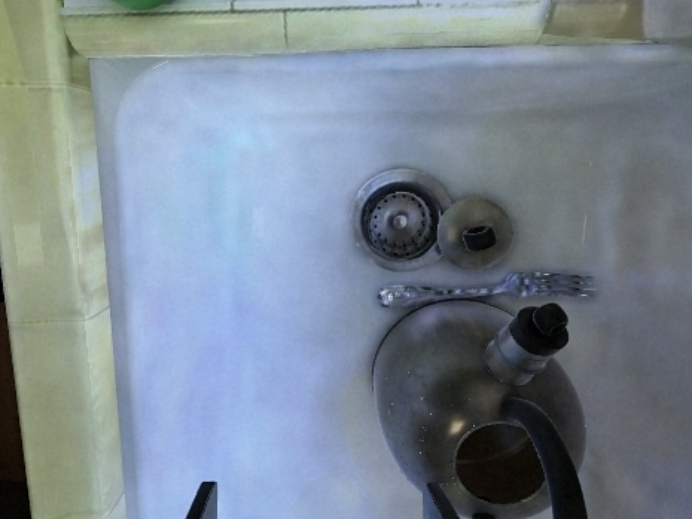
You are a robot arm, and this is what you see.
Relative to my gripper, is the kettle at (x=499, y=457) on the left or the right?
Going by the photo, right.

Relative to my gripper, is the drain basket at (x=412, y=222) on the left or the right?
Going by the photo, right.

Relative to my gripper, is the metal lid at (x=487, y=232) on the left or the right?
Going by the photo, right.

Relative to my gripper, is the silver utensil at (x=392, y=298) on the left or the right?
Going by the photo, right.

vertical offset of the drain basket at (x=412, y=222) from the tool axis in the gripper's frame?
In the gripper's frame, the vertical correction needed to align with the drain basket at (x=412, y=222) is 13.4 cm up.

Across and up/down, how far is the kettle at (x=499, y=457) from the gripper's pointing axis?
Go 21.0 cm to the right and 12.6 cm down.

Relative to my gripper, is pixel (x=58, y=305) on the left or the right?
Going by the photo, left.

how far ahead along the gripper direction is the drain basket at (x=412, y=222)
26.2 cm more.

